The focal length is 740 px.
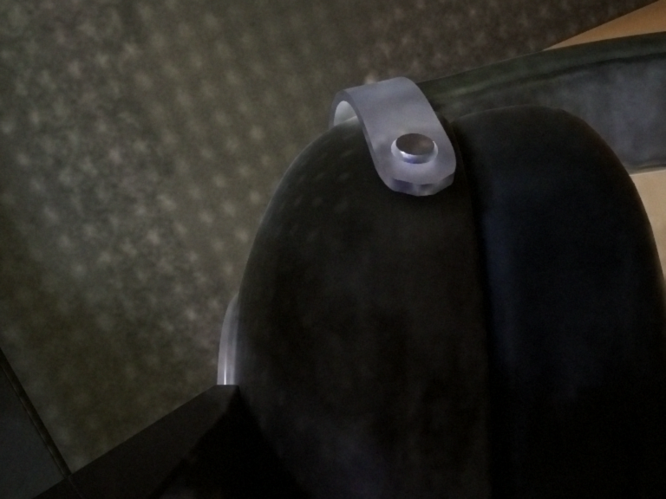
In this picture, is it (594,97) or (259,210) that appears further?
(259,210)

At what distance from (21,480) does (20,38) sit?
36.7 cm

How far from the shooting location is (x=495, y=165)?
0.324 ft

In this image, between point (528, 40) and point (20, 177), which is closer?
point (20, 177)

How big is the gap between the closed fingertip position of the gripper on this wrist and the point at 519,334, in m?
0.030

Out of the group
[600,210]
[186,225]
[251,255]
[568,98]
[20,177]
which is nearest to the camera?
[600,210]

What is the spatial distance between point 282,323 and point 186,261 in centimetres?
61.3

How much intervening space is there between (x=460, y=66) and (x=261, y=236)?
67.4cm

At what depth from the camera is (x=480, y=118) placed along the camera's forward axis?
11.5cm

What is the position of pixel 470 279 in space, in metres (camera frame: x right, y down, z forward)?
(0.016, 0.004, 0.088)

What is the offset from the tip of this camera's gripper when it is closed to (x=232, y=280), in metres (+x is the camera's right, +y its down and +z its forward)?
(-0.106, 0.005, 0.599)

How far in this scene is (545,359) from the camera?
83mm

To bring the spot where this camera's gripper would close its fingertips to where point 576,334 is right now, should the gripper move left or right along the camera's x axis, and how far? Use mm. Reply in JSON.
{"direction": "right", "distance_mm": 17}

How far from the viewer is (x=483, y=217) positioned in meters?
0.095

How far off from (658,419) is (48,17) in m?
0.651

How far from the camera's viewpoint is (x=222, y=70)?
2.221 ft

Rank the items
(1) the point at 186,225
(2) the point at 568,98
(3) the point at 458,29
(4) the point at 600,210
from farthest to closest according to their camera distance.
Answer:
(3) the point at 458,29 → (1) the point at 186,225 → (2) the point at 568,98 → (4) the point at 600,210

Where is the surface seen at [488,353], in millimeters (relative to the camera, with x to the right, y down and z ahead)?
(18, 12, 87)

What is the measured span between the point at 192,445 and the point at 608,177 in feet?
0.199

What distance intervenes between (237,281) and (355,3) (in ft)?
0.950

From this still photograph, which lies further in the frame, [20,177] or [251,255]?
[20,177]

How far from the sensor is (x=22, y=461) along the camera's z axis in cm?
59.9

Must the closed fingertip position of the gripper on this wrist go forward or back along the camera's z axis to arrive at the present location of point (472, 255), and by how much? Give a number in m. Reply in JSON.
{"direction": "back", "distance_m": 0.019}

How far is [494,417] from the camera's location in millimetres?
85

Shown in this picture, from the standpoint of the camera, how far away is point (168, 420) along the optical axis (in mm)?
90

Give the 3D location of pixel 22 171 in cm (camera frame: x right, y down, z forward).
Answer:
(-26.9, -6.8, 63.9)

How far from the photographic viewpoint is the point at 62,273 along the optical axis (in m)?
0.661
